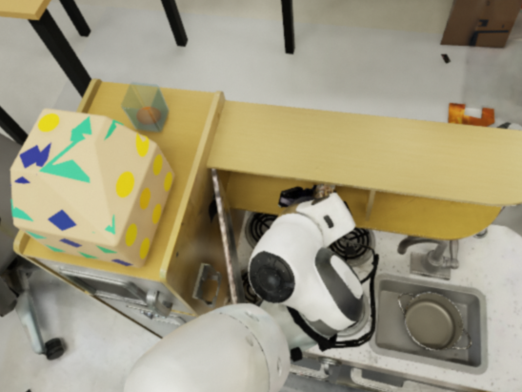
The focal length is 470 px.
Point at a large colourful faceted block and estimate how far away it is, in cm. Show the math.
Location: (59, 198)
Edges: (14, 161), (162, 212)
Apparent span = √((162 - 14)² + (212 - 161)²) = 157 px
Actual span ≈ 24.0 cm
Depth = focal length · actual span / apparent span = 470 · 24.0 / 157 = 71.8 cm
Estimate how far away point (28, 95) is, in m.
2.383
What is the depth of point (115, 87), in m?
0.987
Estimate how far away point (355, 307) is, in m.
0.649
